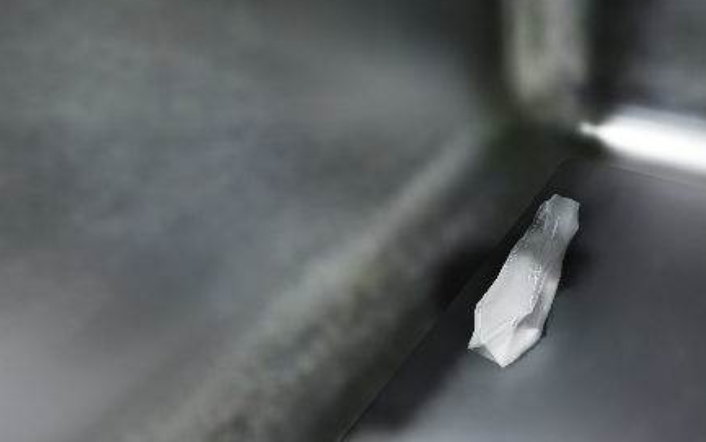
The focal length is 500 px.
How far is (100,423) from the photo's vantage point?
0.452 ft

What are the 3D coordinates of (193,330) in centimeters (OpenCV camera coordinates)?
(-3.5, 2.9, 14.8)

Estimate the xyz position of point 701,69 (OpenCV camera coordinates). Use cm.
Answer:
(16.0, -7.1, 19.1)

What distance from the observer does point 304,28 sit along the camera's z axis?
14.9cm

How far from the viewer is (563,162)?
22.9cm

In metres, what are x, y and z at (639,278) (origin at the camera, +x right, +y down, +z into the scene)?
(0.110, 0.022, 0.162)

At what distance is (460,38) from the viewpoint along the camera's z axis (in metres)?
0.20

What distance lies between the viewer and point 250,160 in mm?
148

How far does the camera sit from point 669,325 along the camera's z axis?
143mm

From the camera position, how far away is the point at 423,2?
179 mm

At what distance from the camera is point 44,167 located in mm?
118

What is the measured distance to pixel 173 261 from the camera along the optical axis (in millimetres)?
140
